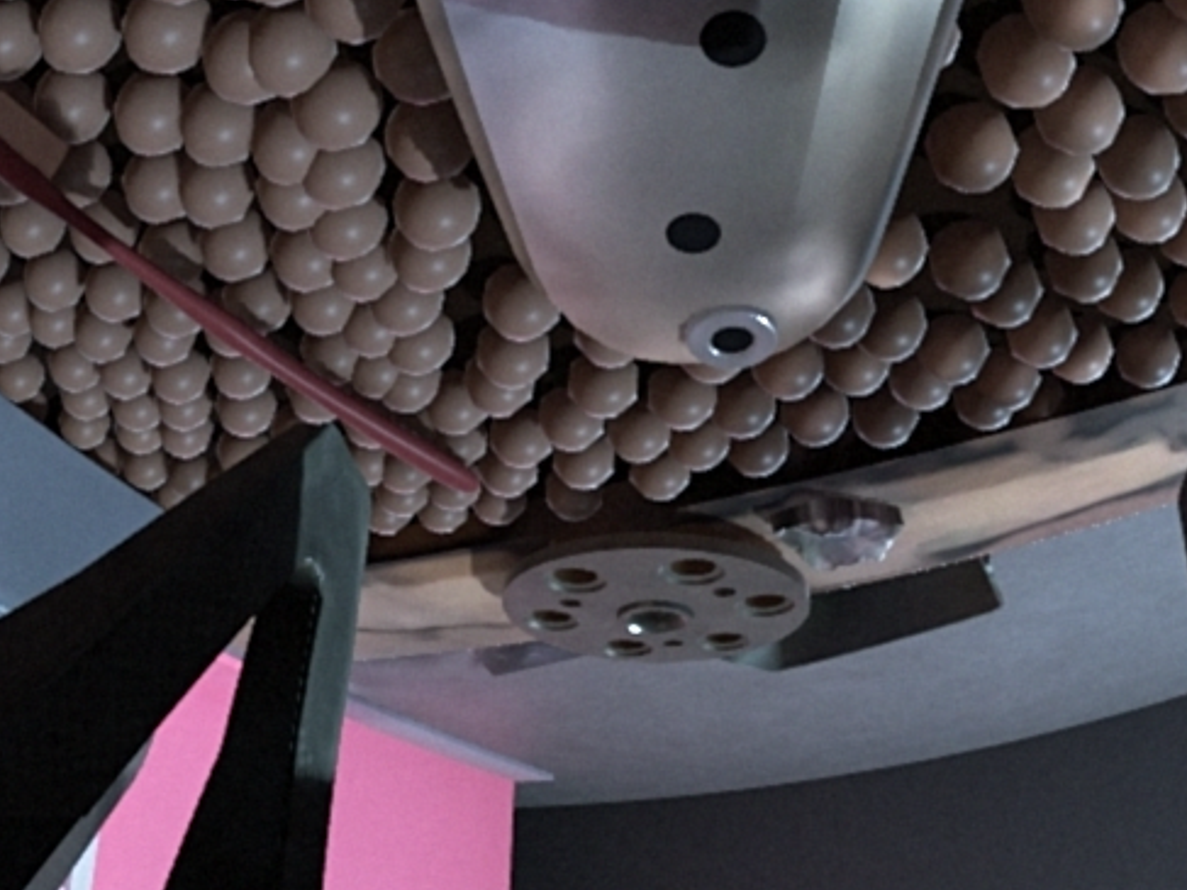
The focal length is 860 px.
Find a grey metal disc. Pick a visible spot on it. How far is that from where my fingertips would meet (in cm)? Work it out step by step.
Where the fingertips would meet: at (789, 475), depth: about 8.8 cm
Grey metal disc: at (651, 588), depth: about 29.3 cm
Forward = object depth - fingertip depth = 29.3 - 8.8 = 20.5 cm
Right of the fingertips: about -3.1 cm
Down from the fingertips: about 7.4 cm
Distance = sqrt(forward^2 + right^2 + down^2) = sqrt(20.5^2 + (-3.1)^2 + 7.4^2) = 22.0 cm
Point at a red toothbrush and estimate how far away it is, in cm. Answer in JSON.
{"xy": [13, 152], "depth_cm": 13.6}
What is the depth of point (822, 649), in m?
1.202
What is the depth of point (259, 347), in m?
0.193
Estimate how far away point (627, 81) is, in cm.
11.5
